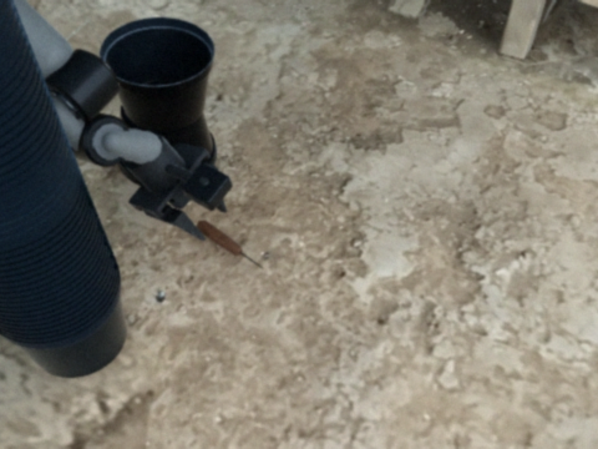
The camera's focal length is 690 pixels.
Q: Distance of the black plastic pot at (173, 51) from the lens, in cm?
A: 98.2
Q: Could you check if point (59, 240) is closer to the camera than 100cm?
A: yes
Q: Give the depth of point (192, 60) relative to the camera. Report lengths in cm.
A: 97.9
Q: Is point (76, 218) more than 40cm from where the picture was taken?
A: yes
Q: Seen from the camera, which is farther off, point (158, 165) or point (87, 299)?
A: point (158, 165)
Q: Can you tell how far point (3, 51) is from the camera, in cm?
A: 49.4
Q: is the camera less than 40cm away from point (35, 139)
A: no
